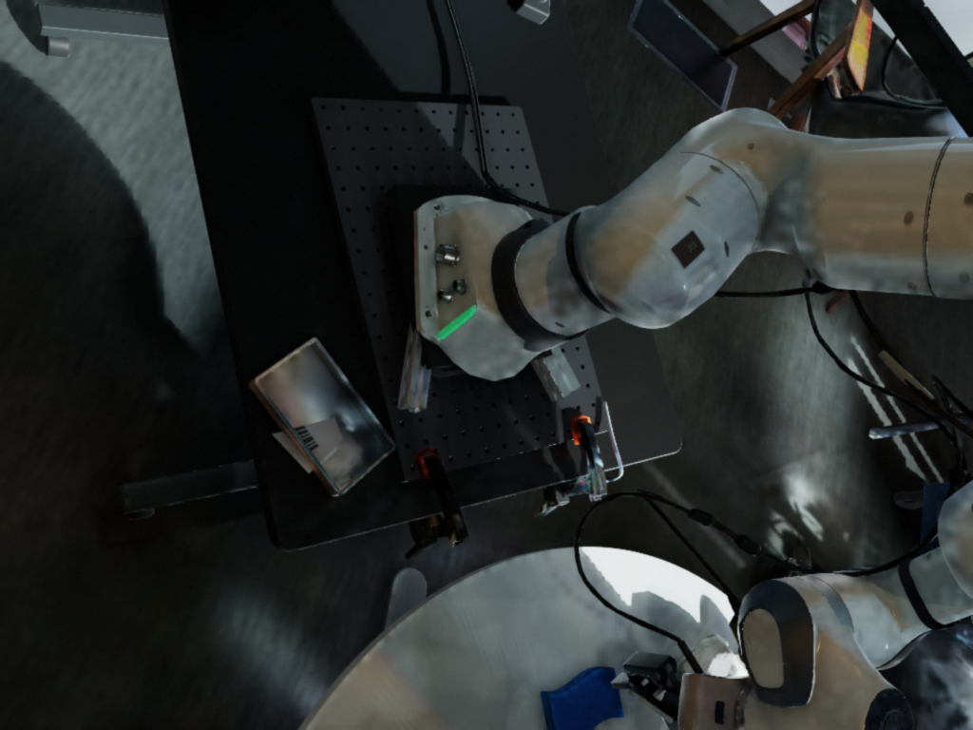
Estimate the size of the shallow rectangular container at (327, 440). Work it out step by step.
Actual span ≈ 15.0 cm
Edges: (276, 362), (361, 476)
Span in pixels = sqrt((361 - 276)^2 + (476 - 362)^2) = 142 px
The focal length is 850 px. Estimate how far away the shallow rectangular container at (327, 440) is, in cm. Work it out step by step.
Distance = focal length * actual span / span in pixels = 850 * 15.0 / 142 = 89.8 cm
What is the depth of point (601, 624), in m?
1.12
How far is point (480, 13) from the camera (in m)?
1.18
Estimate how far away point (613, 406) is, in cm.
113.1
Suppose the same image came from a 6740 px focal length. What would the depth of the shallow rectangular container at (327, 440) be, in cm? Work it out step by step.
Distance = focal length * actual span / span in pixels = 6740 * 15.0 / 142 = 712.0 cm
